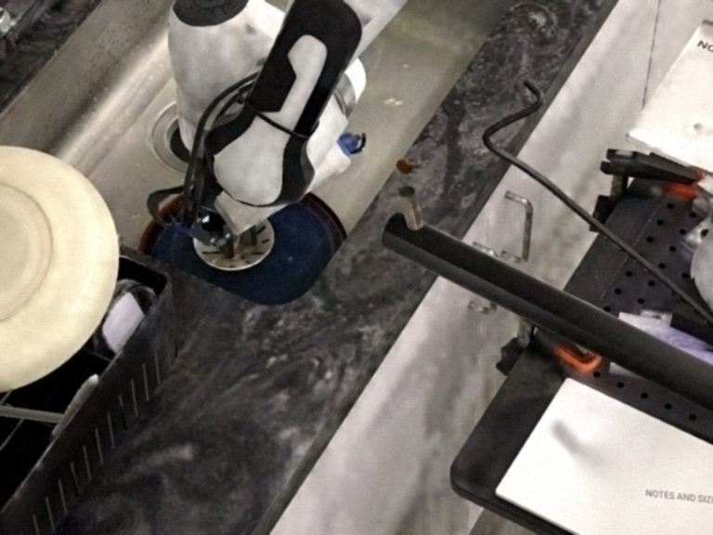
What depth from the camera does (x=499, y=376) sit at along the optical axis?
2.252 m

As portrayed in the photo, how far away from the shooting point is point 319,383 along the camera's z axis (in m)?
1.695

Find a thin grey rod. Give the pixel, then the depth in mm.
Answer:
(53, 419), 1498 mm

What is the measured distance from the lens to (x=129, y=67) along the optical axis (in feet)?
6.915

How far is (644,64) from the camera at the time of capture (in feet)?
7.585

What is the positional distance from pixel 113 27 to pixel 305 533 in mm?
630

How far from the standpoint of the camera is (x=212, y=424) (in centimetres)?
167.0

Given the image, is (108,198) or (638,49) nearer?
(108,198)

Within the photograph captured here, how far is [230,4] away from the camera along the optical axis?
5.370 ft

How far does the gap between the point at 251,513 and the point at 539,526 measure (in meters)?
0.292

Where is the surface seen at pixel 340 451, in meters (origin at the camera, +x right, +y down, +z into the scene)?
(-0.015, 0.174, 1.764)

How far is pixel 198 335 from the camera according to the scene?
172.9 cm

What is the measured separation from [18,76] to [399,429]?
537 mm

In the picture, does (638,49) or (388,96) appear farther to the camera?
(638,49)

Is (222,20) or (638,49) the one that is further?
(638,49)

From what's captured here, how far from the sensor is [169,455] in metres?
1.651

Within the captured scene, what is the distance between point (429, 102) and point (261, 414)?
551 millimetres

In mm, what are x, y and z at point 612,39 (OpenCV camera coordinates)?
(288, -257, 2108)
